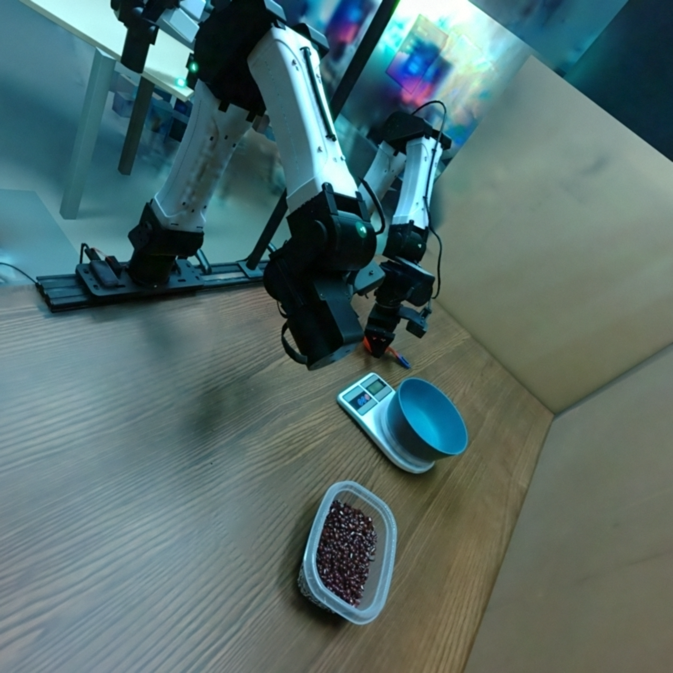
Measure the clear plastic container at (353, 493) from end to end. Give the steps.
True size ≈ 16.1 cm
Edge pixels: (335, 613), (368, 490)
Size in pixels = √((368 − 335)² + (613 − 490)²) = 127 px
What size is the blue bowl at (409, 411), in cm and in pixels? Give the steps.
True size ≈ 16.2 cm
Edge pixels: (395, 392), (456, 454)
Size in pixels = √((456 − 395)² + (454 − 392)²) = 87 px
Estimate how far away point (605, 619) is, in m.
0.452
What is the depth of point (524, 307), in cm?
127.6
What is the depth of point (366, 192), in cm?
91.3
